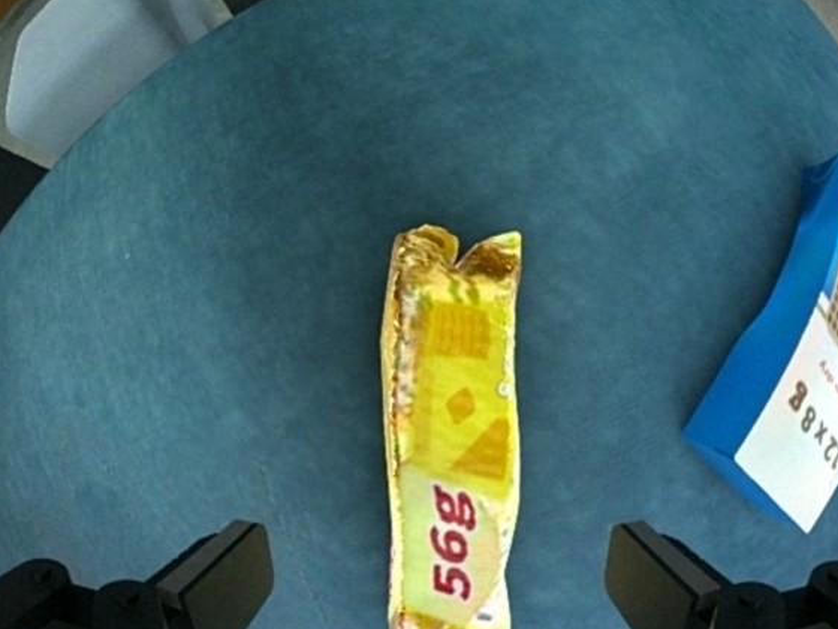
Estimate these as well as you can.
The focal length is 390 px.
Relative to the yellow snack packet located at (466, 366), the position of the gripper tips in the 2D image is lower.
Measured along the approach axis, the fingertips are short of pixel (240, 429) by 9 cm.
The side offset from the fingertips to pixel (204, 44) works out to 16 cm to the left.
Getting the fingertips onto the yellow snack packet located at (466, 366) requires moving 1 cm to the right, 5 cm up and 4 cm forward.
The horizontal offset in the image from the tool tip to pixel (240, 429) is 10 cm to the left.
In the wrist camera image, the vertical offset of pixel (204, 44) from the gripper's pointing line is 25 cm up.
